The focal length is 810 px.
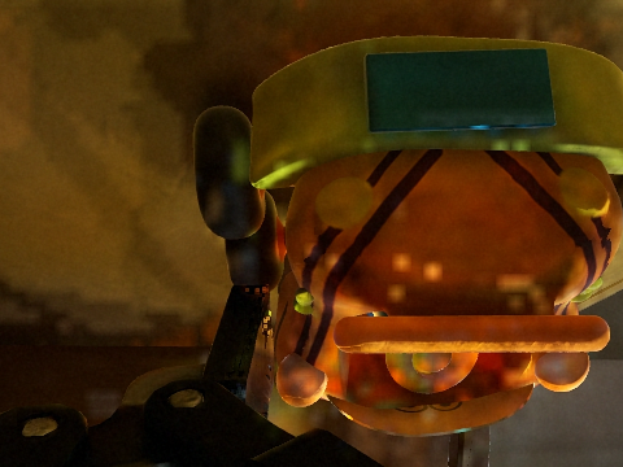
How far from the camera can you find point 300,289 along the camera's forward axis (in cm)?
15.8

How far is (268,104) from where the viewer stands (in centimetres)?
15.2

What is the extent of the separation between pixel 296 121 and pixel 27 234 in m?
0.136

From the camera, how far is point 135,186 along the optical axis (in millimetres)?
219

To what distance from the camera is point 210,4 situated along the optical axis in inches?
5.76

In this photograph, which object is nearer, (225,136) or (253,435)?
(253,435)

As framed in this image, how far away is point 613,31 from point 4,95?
0.413ft

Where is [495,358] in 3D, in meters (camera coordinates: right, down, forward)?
(0.044, 0.030, 0.193)

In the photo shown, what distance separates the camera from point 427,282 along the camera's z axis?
0.135 metres

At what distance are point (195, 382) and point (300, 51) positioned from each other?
0.247 feet

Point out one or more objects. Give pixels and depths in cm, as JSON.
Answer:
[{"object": "orange toy car", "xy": [427, 335], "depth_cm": 13.2}]

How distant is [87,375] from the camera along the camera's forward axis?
1.266 feet

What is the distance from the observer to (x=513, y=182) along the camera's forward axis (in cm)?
13.5

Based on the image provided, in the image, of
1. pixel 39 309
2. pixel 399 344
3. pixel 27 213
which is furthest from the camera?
pixel 39 309

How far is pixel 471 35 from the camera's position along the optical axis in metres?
0.158

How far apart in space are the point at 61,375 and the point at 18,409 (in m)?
0.288

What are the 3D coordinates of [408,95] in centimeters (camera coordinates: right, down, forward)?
(1.6, -2.3, 13.6)

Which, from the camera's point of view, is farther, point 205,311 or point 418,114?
point 205,311
